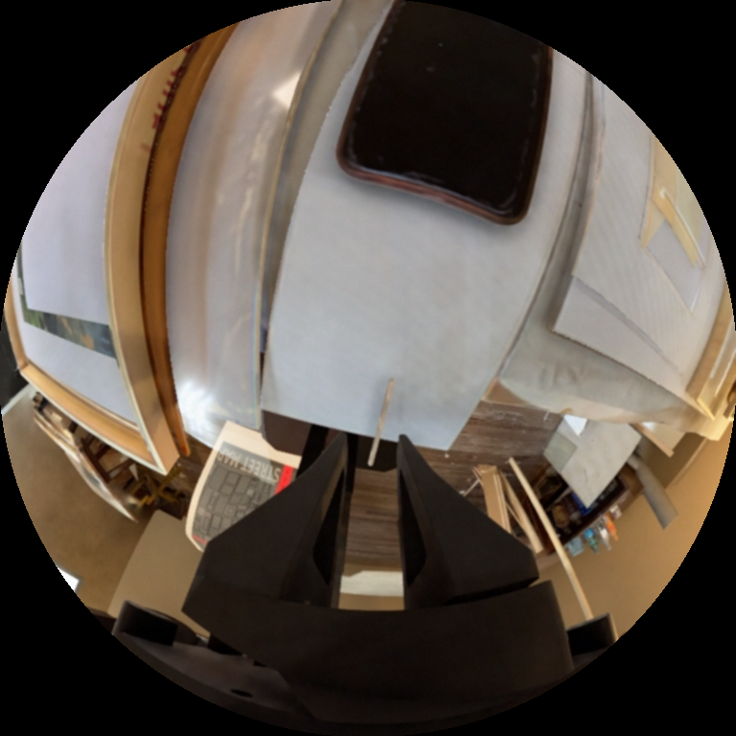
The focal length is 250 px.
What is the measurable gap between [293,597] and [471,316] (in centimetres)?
11.1

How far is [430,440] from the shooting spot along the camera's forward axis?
13.5cm

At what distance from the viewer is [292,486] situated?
6.2 centimetres

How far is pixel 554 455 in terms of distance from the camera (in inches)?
48.39

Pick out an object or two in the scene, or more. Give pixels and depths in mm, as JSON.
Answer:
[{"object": "black smartphone", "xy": [436, 112], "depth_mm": 54}, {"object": "brown board", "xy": [155, 264], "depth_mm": 82}, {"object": "clear plastic sheet", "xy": [220, 148], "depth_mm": 63}]

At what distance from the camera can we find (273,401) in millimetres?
126

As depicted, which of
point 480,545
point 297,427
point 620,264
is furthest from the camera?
point 297,427

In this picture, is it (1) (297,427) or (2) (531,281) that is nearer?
(2) (531,281)

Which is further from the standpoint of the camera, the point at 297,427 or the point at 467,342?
the point at 297,427

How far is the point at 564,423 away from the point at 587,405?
1504mm

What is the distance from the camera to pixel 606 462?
0.865 meters

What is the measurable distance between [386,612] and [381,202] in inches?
4.46

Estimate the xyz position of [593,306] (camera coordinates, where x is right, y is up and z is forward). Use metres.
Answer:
(0.110, 0.030, 0.087)

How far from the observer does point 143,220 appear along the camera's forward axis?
7.0 cm

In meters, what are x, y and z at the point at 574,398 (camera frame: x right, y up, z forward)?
(0.128, -0.019, 0.121)

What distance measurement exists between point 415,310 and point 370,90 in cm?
9.1

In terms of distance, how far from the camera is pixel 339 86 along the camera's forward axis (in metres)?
0.055

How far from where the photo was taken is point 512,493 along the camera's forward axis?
4.049 ft
